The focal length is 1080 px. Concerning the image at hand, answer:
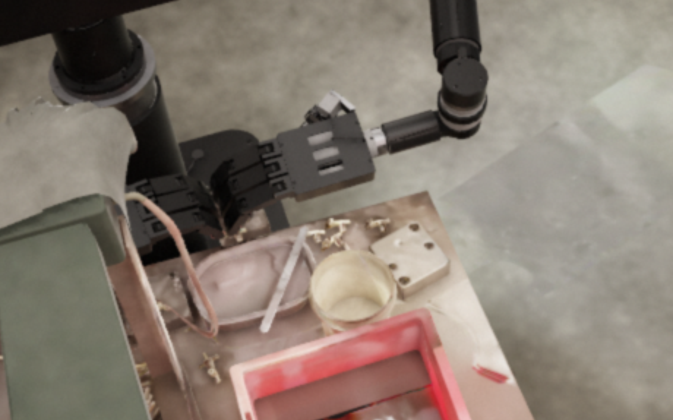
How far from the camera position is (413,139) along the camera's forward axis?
5.567 feet

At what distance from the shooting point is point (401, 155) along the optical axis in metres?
2.948

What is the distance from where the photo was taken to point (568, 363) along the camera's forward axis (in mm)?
2553

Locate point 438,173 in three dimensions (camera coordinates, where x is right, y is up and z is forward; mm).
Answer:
(272, 98, 2905)

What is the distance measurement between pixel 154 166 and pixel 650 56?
5.733 ft

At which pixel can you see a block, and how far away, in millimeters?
(419, 250), 1752 millimeters

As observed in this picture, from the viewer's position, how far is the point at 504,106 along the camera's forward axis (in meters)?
3.026

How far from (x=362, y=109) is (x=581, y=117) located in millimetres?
607

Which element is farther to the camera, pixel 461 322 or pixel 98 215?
pixel 461 322

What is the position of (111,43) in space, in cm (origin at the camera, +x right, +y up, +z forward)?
(-34.9, 25.9, 168.6)

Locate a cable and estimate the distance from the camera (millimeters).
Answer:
[174, 230], 1421 millimeters

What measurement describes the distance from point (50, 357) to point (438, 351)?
60.7cm

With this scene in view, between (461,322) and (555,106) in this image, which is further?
(555,106)

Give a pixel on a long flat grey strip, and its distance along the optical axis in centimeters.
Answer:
(302, 237), 176.5 centimeters

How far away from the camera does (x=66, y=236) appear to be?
1233 mm

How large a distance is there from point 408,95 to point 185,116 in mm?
639

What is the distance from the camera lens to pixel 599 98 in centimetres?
301.9

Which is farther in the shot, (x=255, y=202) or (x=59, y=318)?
(x=255, y=202)

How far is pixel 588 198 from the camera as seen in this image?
9.268ft

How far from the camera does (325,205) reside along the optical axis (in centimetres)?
286.7
